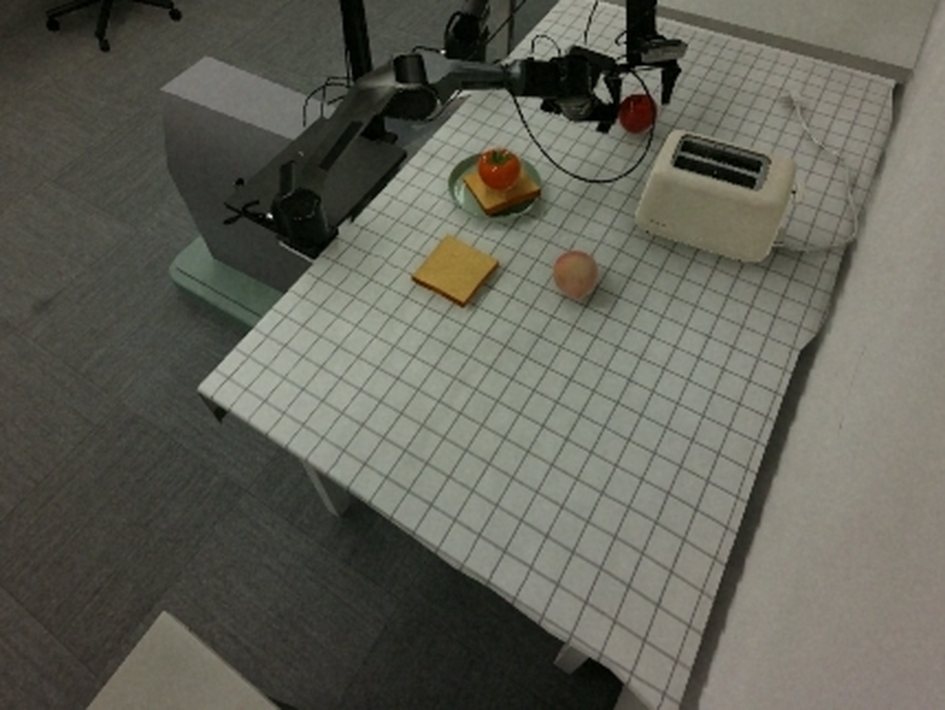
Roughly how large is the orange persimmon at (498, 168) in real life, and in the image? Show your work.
Physical size: about 8.1 cm
Opposite edges: (483, 184), (514, 154)
Size in the image = sqrt((514 - 483)^2 + (184 - 154)^2) = 43 px
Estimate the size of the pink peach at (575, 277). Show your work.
Physical size: about 8.0 cm
Opposite edges: (575, 251), (575, 298)
Size in the image = 298 - 251 = 47 px
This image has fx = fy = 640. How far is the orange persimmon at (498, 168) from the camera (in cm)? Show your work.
Distance from the camera = focal length * physical size / size in the image = 640 * 8.1 / 43 = 120.6 cm
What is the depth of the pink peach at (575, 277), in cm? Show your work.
Distance from the camera = focal length * physical size / size in the image = 640 * 8.0 / 47 = 108.9 cm
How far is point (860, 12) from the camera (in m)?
1.561
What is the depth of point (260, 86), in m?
1.586
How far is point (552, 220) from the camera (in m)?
1.219
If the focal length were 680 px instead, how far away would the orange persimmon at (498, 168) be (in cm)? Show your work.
Distance from the camera = focal length * physical size / size in the image = 680 * 8.1 / 43 = 128.1 cm
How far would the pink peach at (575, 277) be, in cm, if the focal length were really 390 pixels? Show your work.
Distance from the camera = focal length * physical size / size in the image = 390 * 8.0 / 47 = 66.4 cm
